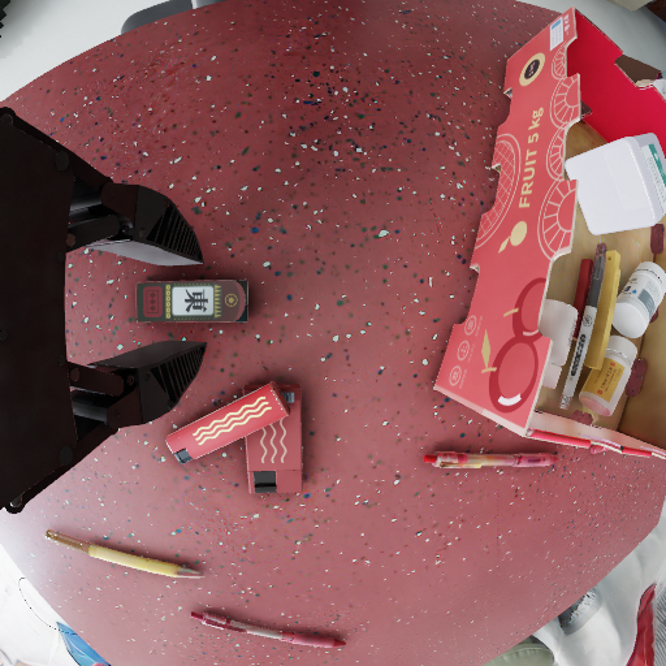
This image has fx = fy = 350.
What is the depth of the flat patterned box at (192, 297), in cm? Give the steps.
Physical size ≈ 2.3 cm
Edge pixels: (192, 280), (192, 322)
Size in the image = 322 − 280 = 42 px
Distance from the camera = focal length × physical size ÷ size in the image = 350 × 2.3 ÷ 42 = 19.2 cm
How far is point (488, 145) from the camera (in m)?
0.216
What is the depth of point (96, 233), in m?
0.089
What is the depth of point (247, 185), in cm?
19.1
